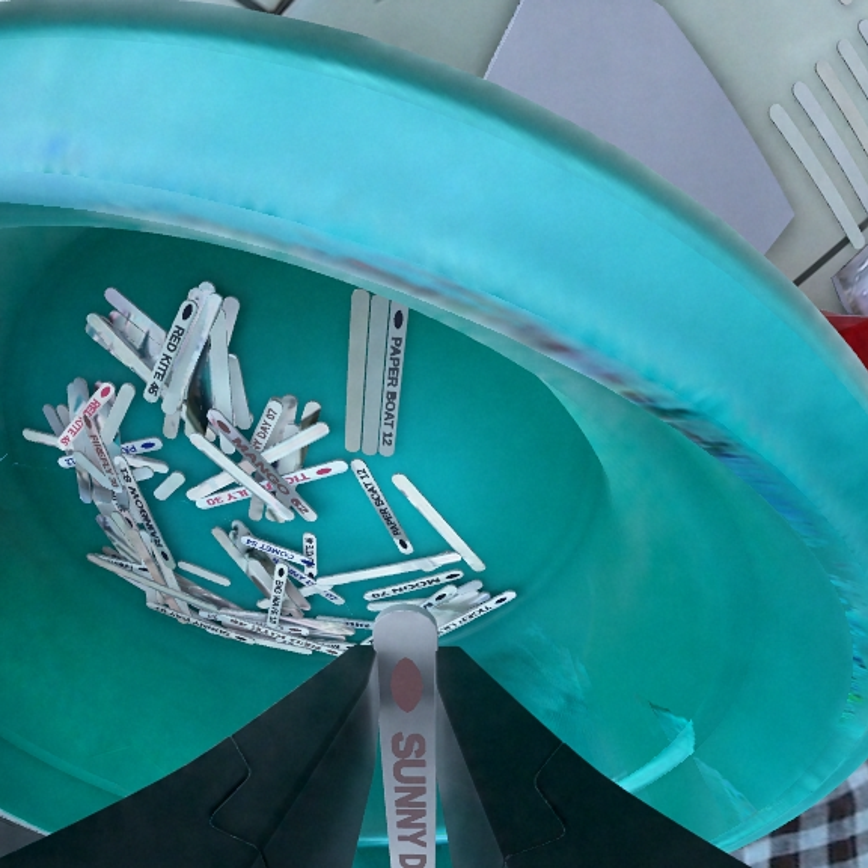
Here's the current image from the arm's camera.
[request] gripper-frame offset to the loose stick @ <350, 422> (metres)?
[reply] In the end effector's own frame, reaching the loose stick @ <350, 422> takes a move of 0.046 metres to the left, 0.046 metres down and 0.274 metres forward.
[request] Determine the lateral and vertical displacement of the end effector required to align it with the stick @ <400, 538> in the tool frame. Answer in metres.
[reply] Move the gripper 0.018 metres to the left and 0.145 metres down.
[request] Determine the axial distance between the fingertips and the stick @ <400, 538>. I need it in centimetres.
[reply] Around 30.9 centimetres forward.
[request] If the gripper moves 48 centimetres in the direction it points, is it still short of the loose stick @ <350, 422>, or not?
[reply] no
